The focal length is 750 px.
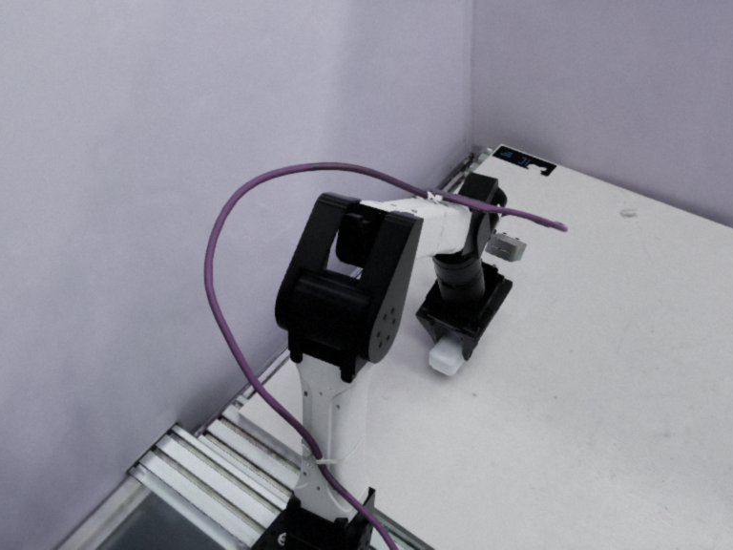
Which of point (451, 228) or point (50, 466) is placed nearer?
point (451, 228)

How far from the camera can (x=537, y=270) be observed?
1169mm

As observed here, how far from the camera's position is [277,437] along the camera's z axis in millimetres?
1001

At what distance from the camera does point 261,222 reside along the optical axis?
103.0cm

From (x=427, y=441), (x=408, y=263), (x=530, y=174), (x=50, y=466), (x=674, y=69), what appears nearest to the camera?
(x=408, y=263)

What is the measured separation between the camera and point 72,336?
0.83 meters

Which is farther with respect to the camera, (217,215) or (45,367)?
(217,215)

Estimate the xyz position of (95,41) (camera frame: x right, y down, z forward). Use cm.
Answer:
(-25.7, -22.2, 70.9)

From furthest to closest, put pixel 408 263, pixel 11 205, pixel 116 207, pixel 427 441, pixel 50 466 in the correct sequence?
pixel 427 441 > pixel 50 466 > pixel 116 207 > pixel 11 205 > pixel 408 263

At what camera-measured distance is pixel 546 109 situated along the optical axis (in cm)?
130.7

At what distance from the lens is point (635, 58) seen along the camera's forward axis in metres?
1.14

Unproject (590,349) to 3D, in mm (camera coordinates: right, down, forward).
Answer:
(312, 105, 1059)

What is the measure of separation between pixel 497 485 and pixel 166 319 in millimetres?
462

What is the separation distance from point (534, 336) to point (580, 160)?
0.41m

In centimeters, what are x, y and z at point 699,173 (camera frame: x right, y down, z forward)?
(52.5, -16.1, 120.2)

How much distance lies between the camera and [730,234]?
46.78 inches

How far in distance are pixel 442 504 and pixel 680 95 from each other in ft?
2.29

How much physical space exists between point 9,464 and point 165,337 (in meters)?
0.23

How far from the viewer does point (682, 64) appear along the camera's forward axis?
1101mm

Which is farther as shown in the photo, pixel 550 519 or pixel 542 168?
pixel 542 168

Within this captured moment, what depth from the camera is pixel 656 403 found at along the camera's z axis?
3.255 ft

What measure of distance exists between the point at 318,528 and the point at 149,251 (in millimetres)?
371

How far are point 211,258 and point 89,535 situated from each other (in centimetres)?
49.8
